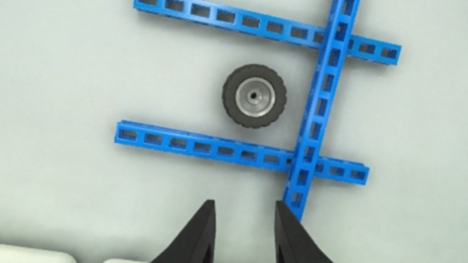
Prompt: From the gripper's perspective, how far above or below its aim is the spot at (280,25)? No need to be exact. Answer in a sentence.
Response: You need 6 cm up.

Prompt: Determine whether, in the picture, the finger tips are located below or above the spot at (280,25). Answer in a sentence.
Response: The finger tips appear below the spot at (280,25) in the picture.

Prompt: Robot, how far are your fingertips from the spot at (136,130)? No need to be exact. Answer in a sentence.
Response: The fingertips are 6 cm from the spot at (136,130).

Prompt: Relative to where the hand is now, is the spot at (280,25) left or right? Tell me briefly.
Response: Should be right.

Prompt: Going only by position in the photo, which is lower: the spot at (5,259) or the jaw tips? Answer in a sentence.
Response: The spot at (5,259) is lower in the photo.

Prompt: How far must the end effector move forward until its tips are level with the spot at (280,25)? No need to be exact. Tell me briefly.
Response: Roughly 6 cm ahead of the tips.

